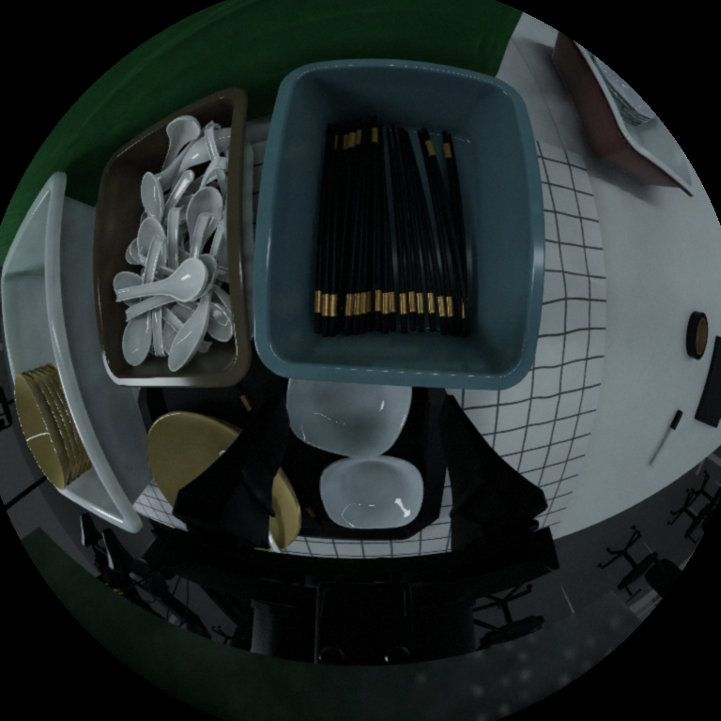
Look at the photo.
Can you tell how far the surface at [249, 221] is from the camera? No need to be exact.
24 cm.

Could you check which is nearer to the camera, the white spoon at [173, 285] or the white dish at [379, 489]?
The white spoon.

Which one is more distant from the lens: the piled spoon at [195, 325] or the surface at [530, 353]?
The piled spoon at [195, 325].

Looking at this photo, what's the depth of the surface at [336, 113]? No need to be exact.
19 cm.

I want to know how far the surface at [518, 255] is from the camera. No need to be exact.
18 cm.

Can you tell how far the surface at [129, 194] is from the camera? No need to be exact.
20 cm.

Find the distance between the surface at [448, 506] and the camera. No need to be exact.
33 cm.

